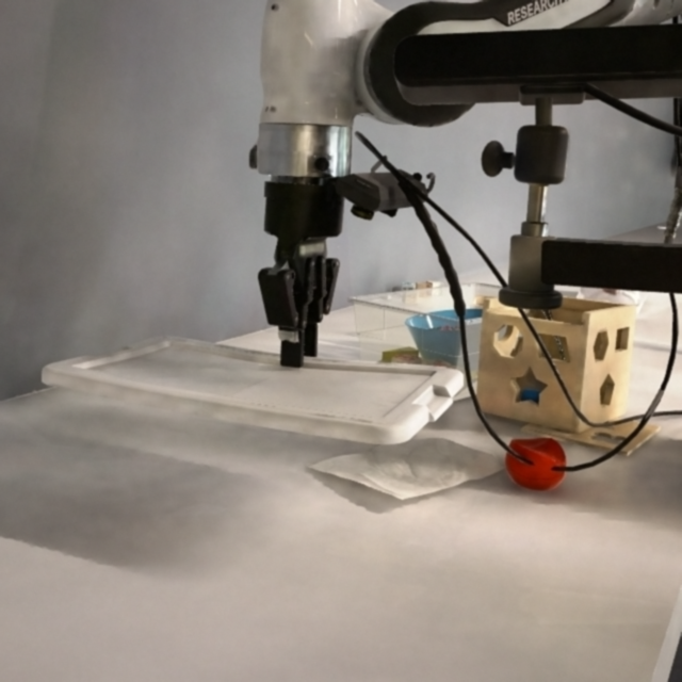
By my estimate, the white bin lid located at [340, 404] is 742 mm from the camera.
Between the white tissue sheet located at [438, 456] and pixel [183, 209], the one closer to the camera is the white tissue sheet located at [438, 456].
The distance from the camera to the red toy located at [548, 478] comes out to 872 mm.
The Euclidean distance from pixel [233, 556] to the white tissue sheet located at [438, 456] measures 306 mm.
Pixel [447, 422] and pixel [233, 556] differ in depth, and the closer of them is pixel [233, 556].
A string stretched from the red toy located at [548, 478] to the white bin lid located at [340, 404] would measure 252 mm.
